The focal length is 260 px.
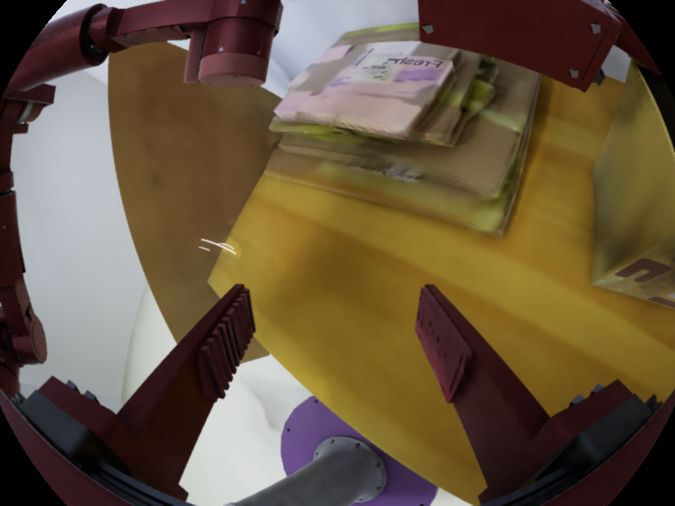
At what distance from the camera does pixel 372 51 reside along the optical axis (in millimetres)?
286

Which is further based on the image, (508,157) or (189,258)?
(189,258)

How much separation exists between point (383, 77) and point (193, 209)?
0.444 m

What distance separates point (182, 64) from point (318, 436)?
100.9cm

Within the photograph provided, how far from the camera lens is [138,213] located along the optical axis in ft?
1.220

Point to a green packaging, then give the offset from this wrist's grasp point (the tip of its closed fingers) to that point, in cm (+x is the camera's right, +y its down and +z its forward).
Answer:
(484, 91), offset (17.3, -21.1, 12.0)

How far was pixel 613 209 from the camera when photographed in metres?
0.123

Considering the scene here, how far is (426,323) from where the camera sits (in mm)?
89

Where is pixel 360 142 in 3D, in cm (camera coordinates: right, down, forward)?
(3.0, -14.4, 31.0)

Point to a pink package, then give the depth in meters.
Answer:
(381,83), 0.253 meters

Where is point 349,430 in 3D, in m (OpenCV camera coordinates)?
(0.035, 0.527, 0.634)

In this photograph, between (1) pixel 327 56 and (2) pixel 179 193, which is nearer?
(1) pixel 327 56

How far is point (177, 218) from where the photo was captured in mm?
456

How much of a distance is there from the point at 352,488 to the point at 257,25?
2.692ft

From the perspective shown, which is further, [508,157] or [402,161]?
[402,161]

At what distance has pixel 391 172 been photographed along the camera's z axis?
29.8 cm

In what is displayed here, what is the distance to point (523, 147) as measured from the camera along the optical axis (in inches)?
8.52

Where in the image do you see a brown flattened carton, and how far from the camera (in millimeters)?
[454,98], 226 millimeters

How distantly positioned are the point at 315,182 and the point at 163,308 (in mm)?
479

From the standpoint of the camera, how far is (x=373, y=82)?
0.261 metres
